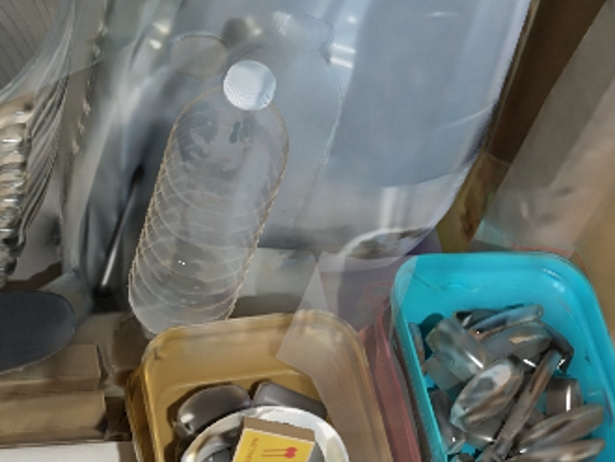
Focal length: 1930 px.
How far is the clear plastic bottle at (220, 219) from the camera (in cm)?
127.0
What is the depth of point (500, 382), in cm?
128.2
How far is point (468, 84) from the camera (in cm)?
135.9
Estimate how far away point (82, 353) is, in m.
1.35
